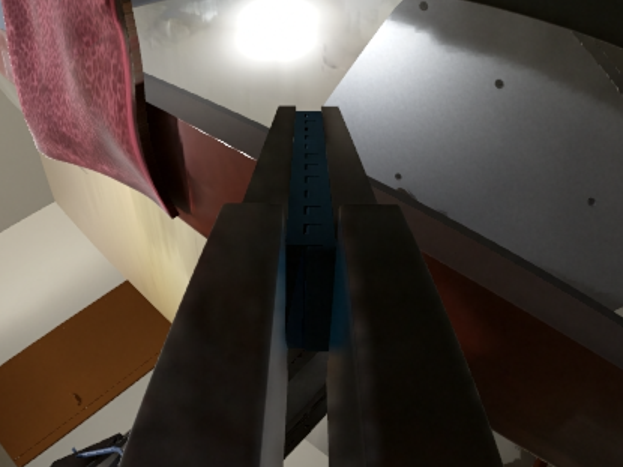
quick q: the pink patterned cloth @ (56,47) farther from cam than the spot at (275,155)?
Yes

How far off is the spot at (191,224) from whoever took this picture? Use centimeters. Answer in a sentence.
The spot at (191,224) has a depth from the camera of 30.5 cm.

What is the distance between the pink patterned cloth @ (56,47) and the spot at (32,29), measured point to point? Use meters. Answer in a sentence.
Measured point to point, the pink patterned cloth @ (56,47) and the spot at (32,29) are 0.074 m apart.

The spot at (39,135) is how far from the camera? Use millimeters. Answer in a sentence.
From where the picture was taken, the spot at (39,135) is about 378 mm away.

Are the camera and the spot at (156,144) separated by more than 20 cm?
Yes

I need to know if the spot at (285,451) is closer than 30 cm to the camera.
No

